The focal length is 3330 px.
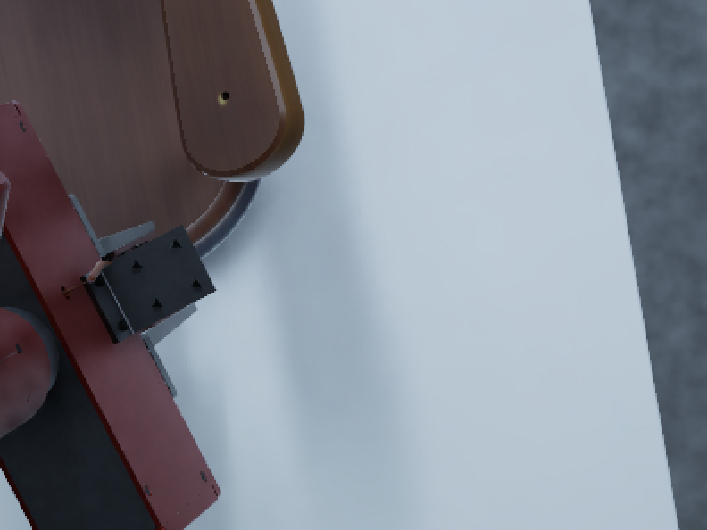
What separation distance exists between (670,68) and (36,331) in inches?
44.61

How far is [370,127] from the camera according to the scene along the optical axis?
1.392m

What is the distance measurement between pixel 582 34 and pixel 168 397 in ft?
0.957

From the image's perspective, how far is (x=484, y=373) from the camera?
1.372m

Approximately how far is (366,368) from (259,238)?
7.0 centimetres

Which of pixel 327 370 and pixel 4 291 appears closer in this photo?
pixel 4 291

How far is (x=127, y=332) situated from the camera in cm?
119.9

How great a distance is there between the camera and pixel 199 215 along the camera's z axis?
1365 millimetres

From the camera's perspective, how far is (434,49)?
140.1cm

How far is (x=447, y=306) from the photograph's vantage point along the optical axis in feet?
4.519

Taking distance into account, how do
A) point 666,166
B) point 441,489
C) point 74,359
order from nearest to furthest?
point 74,359, point 441,489, point 666,166

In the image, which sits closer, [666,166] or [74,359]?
[74,359]

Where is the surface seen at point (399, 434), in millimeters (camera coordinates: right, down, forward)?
(19, 69, 1365)

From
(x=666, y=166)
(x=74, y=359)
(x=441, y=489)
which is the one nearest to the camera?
(x=74, y=359)

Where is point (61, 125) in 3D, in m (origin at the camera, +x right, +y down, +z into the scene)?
(-0.120, -0.057, 1.369)

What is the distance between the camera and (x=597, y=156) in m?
1.395

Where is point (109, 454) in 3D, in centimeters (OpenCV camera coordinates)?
(-8.4, 6.5, 114.9)

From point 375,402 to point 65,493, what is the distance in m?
0.240

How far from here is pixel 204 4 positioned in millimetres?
1210

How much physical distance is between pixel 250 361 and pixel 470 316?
93mm

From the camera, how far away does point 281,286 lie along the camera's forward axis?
54.12 inches

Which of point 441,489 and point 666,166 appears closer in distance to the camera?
point 441,489

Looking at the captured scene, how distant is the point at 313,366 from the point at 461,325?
0.064 meters
